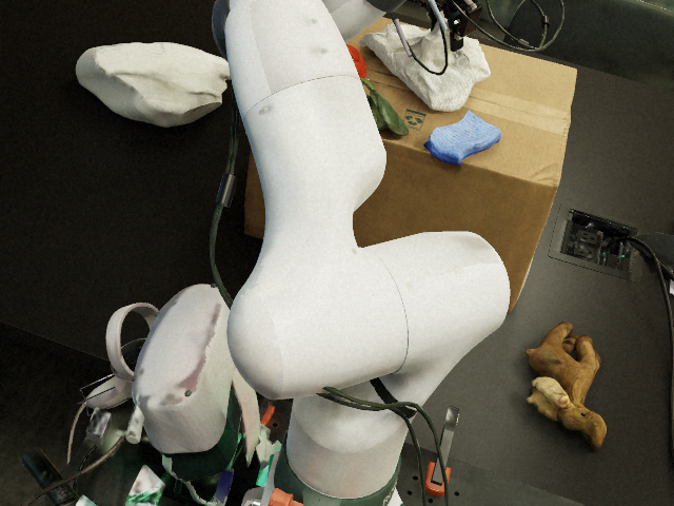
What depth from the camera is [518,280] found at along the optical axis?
155.3cm

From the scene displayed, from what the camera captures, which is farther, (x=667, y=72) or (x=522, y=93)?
(x=667, y=72)

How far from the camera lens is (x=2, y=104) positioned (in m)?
1.822

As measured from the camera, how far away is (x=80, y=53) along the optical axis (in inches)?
78.07

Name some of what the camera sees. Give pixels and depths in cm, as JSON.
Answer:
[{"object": "blue sponge", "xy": [451, 136], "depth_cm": 144.1}, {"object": "white vr controller", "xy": [120, 356], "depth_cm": 110.3}, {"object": "brown toy animal", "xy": [548, 390], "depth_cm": 141.8}, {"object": "white vr headset", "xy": [196, 420], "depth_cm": 97.4}]

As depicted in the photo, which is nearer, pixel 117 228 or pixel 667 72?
pixel 117 228

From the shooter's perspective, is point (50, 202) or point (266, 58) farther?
point (50, 202)

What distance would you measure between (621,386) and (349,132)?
0.872m

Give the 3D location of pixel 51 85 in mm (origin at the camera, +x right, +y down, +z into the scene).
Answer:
(-546, -319, 1887)

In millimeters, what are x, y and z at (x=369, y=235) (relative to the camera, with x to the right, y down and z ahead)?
(51, -28, 1576)

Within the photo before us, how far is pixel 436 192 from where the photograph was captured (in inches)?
58.48

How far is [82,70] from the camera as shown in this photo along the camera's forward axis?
1857mm

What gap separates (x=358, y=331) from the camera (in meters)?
0.773

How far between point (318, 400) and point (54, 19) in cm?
144.3

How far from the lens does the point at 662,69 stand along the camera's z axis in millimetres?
2282

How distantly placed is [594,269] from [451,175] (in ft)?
1.310

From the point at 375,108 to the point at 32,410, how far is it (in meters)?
1.207

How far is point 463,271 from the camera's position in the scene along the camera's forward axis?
82.1 cm
